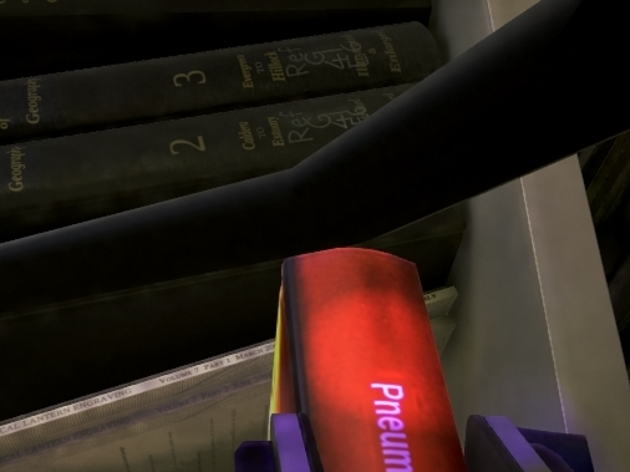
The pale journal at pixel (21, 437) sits 24 cm from the gripper's fingertips.
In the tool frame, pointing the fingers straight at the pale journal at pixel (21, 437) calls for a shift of 12 cm left and 8 cm down.
